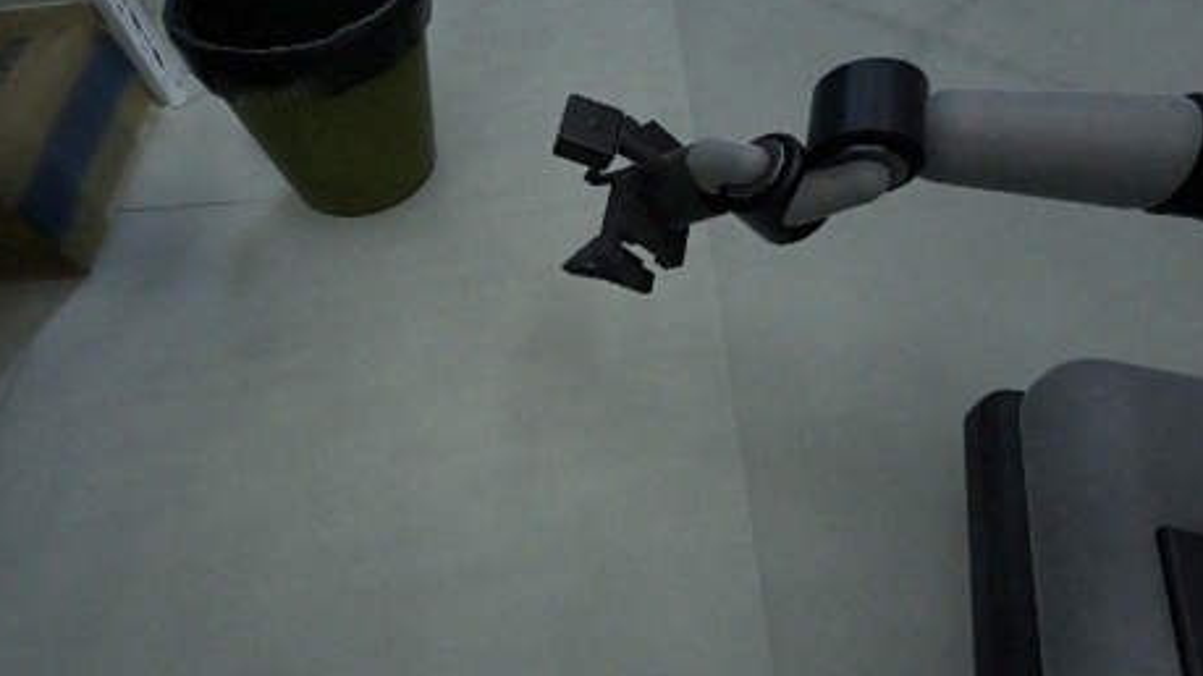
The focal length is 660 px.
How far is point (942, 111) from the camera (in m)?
0.365
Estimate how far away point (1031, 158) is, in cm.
35.4
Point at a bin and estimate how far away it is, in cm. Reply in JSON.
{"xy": [271, 17], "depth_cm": 83.3}
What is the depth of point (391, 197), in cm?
87.1
